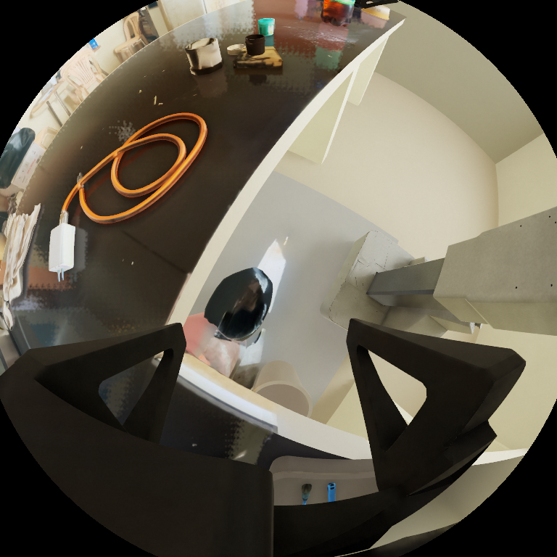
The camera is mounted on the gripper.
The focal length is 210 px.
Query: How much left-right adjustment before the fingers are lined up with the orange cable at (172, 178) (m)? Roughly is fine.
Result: 0.11m left
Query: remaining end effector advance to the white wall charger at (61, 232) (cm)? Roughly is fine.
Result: around 10cm
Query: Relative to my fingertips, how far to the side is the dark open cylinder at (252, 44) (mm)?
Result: 34mm left
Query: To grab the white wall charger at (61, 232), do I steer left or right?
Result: left
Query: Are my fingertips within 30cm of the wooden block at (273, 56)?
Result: no
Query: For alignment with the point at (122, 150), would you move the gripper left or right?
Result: left
